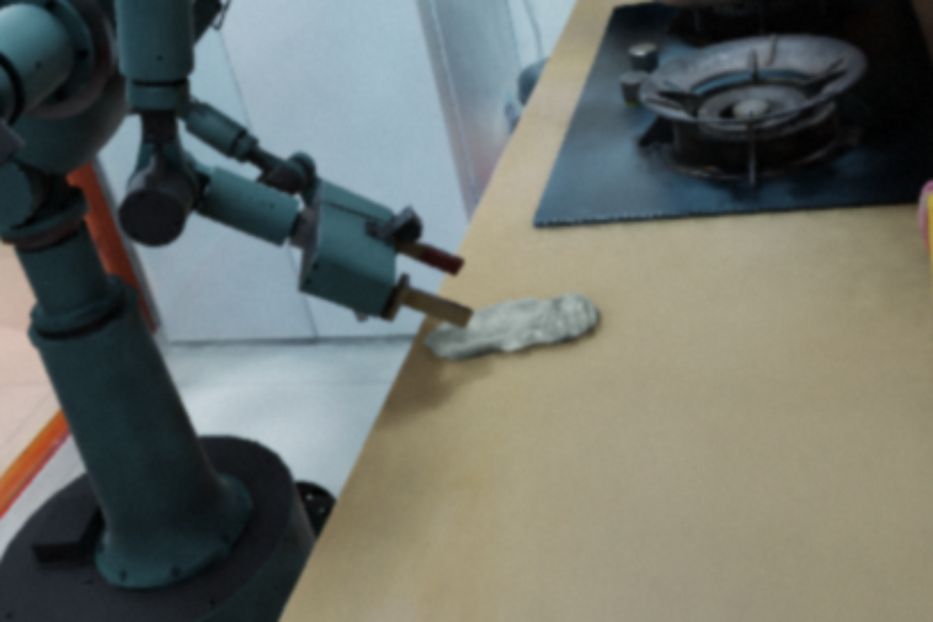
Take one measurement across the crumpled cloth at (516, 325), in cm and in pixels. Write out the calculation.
True size ≈ 16.1 cm
Edges: (428, 345), (596, 308)
Apparent size = √((596 - 428)² + (345 - 308)²) = 172 px
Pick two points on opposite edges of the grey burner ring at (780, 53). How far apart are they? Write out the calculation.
True size ≈ 24.4 cm
Edges: (638, 94), (866, 66)
Apparent size = √((866 - 638)² + (94 - 66)²) = 230 px
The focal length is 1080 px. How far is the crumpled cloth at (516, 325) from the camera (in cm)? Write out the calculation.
Depth = focal length · true size / apparent size = 1080 · 16.1 / 172 = 101.1 cm
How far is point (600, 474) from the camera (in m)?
0.82
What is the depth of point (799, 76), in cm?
138.0
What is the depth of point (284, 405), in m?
2.40
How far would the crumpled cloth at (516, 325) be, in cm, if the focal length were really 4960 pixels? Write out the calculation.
Depth = focal length · true size / apparent size = 4960 · 16.1 / 172 = 464.3 cm
